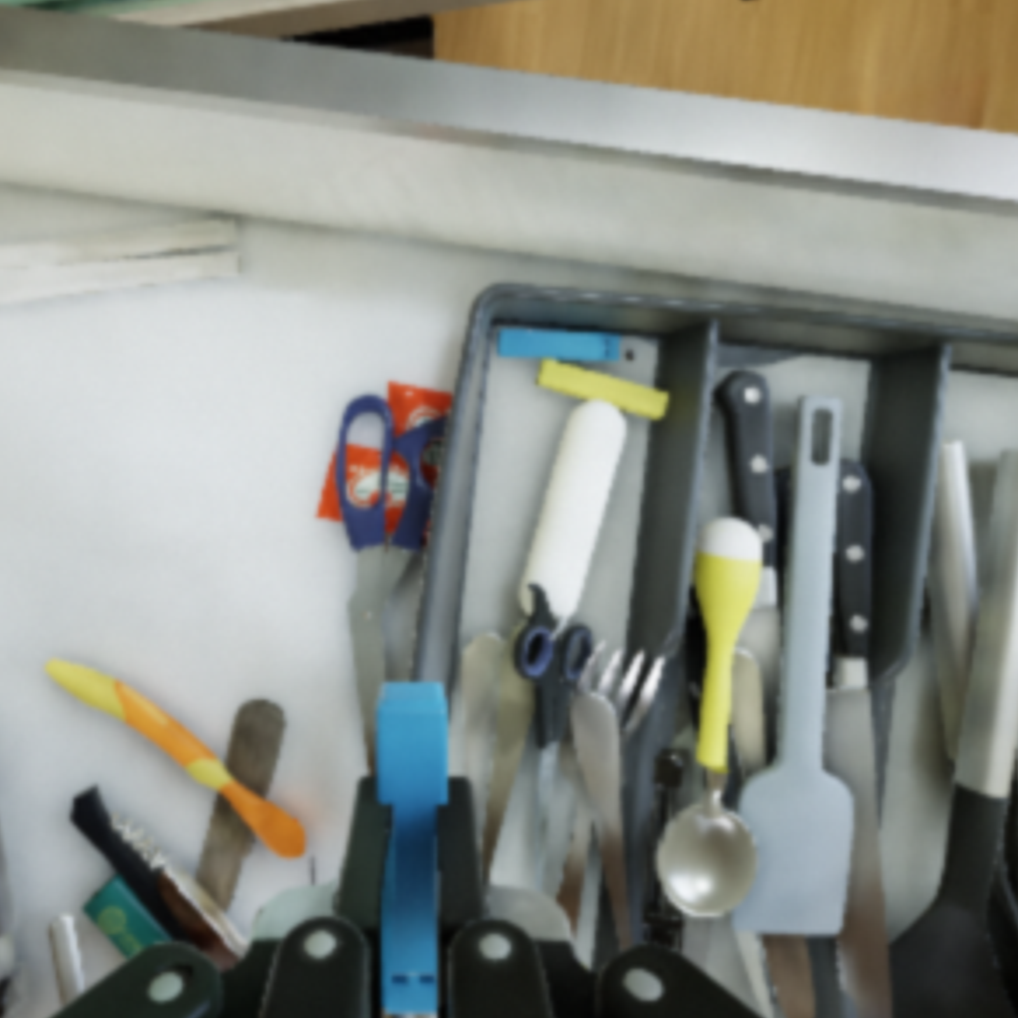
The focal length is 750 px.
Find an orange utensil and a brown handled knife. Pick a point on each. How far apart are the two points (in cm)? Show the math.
Orange utensil: pixel (134, 715), depth ≈ 38.7 cm
Brown handled knife: pixel (260, 764), depth ≈ 39.4 cm
Gap in the image plane ≈ 6.9 cm
Depth gap = 39.4 - 38.7 = 0.7 cm
Distance = sqrt(gap in the image plane^2 + depth gap^2) = sqrt(6.9^2 + 0.7^2) = 6.9 cm
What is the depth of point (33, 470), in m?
0.40
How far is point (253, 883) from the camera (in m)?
0.40
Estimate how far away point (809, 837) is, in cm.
35.7
